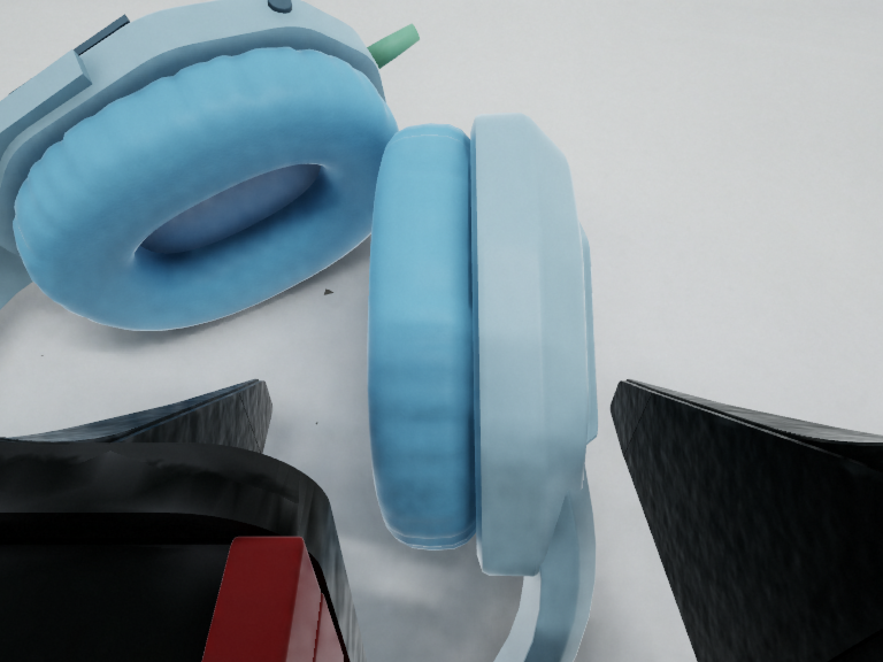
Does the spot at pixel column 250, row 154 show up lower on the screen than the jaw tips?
no
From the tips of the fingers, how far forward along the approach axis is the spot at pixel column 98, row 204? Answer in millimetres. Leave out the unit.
14
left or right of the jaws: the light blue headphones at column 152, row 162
left
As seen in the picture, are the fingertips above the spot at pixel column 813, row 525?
yes
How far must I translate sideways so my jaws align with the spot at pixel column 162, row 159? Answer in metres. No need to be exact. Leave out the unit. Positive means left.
0.06
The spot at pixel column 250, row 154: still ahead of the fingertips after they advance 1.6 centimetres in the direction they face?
yes
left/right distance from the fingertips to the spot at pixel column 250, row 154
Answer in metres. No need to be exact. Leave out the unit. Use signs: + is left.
0.04
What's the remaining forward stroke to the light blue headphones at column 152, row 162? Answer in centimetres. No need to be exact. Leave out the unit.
2
